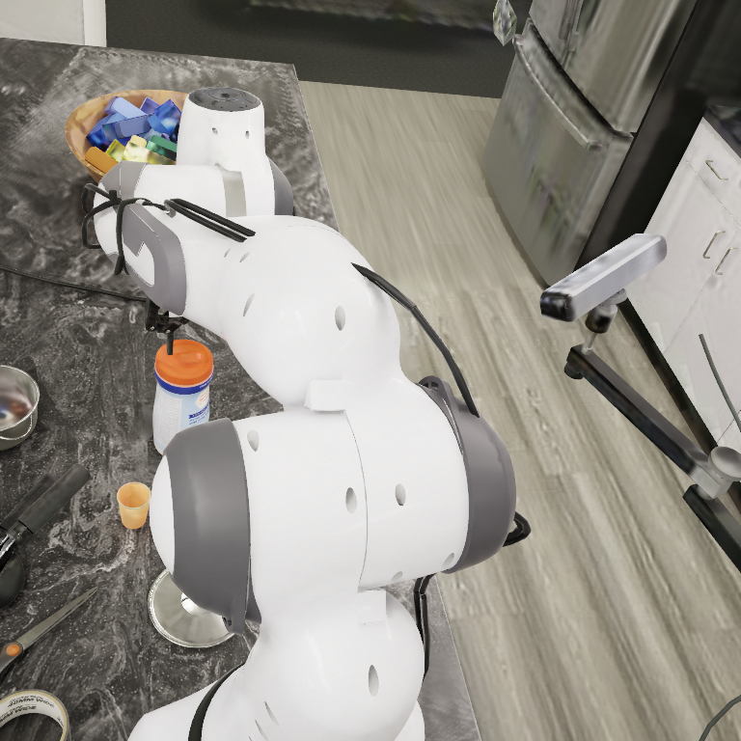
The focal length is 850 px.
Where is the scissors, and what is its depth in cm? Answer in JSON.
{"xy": [12, 654], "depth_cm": 93.7}
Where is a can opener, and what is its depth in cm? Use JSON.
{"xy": [36, 511], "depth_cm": 100.6}
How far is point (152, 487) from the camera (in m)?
0.474
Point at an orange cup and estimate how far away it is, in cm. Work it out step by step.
Position in the image: (131, 516)
Edge pixels: (133, 482), (133, 528)
Apparent size = 528 - 482 = 46 px
True size ≈ 6.0 cm
Distance from the camera = focal length * true size / apparent size = 850 * 6.0 / 46 = 110.9 cm
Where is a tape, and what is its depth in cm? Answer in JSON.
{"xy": [47, 699], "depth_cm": 87.9}
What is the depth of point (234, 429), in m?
0.469
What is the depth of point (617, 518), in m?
2.550
